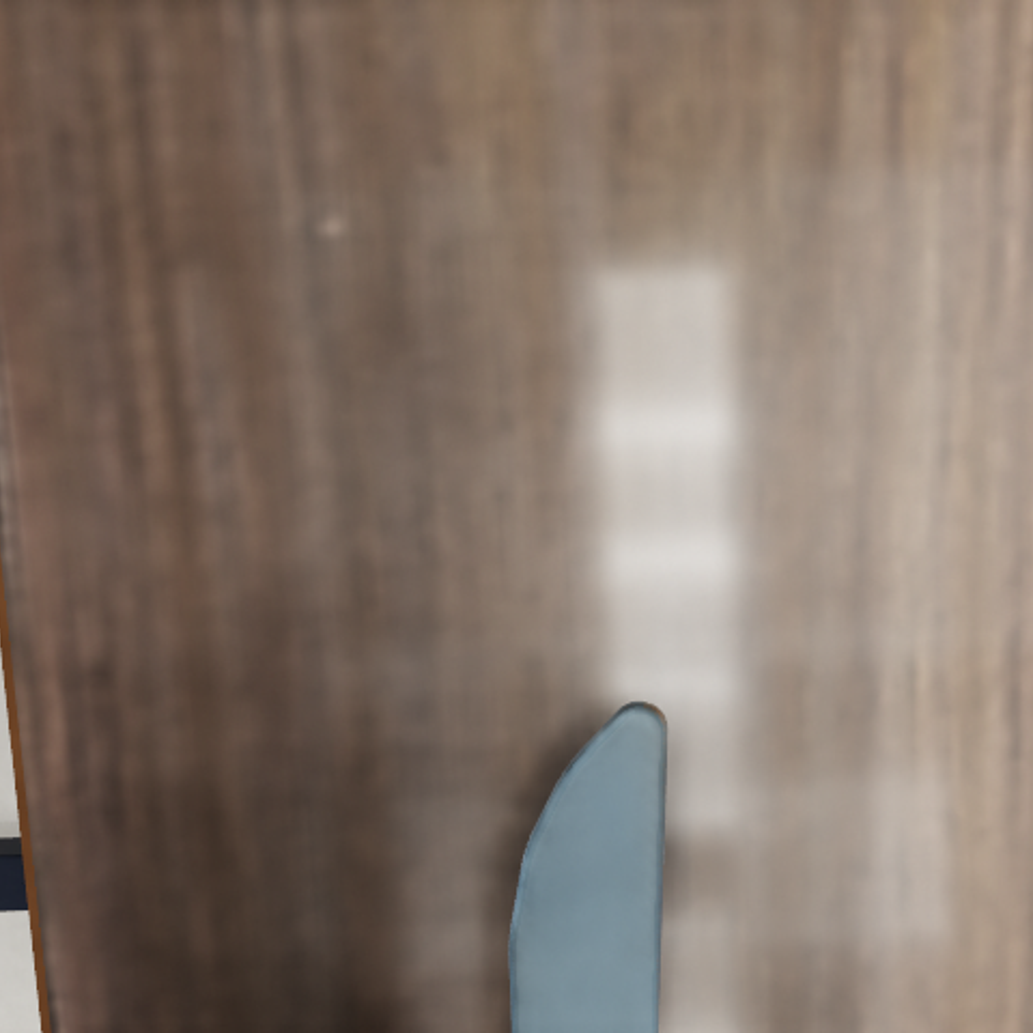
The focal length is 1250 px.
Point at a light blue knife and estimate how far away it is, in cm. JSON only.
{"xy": [558, 967], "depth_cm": 14.4}
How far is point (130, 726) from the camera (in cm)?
14.0
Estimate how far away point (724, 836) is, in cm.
14.6
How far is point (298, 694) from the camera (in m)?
0.141
